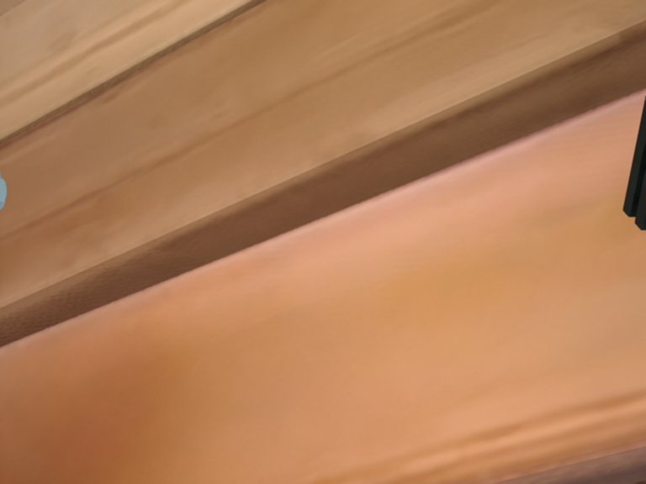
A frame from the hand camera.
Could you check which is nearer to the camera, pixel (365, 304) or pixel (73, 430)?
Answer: Pixel (365, 304).
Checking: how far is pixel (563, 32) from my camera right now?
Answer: 25.1 cm.
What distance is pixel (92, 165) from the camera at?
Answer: 34.2 cm.
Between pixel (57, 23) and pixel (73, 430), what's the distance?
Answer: 23.5 cm.
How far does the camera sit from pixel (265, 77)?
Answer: 31.1 cm.
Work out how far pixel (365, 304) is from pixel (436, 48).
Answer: 10.0 cm.
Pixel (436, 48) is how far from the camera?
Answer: 27.4 cm.
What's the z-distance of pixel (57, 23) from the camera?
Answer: 41.0 cm.
